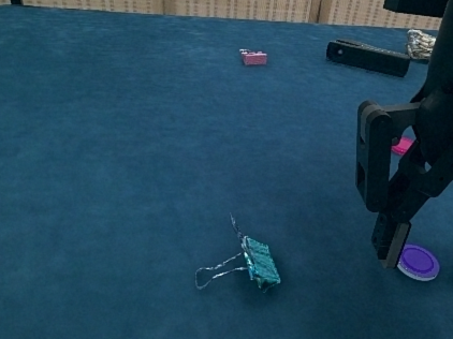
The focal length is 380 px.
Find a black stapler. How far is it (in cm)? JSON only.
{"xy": [381, 64], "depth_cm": 56.6}
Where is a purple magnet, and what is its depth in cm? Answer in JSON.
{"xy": [423, 263], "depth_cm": 26.2}
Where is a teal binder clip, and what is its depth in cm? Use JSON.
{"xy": [268, 279], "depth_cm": 23.8}
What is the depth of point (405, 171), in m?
0.23
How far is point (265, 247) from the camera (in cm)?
25.3
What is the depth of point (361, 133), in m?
0.21
